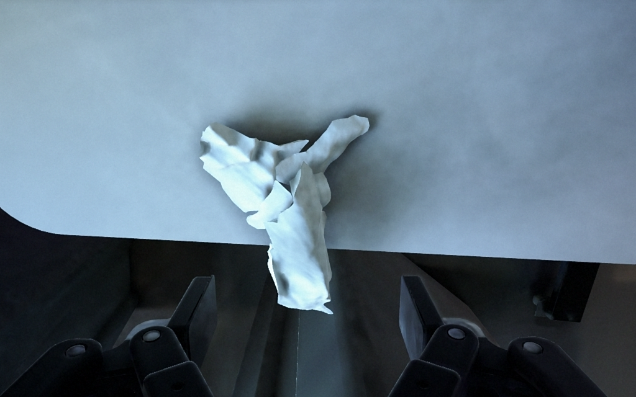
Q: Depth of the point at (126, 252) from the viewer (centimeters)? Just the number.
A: 85.9
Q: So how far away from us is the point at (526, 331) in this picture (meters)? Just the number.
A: 0.958
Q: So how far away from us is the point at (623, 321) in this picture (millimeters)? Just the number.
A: 957
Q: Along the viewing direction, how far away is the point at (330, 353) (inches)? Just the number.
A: 14.8
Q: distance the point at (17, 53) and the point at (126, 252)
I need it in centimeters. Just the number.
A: 73.6
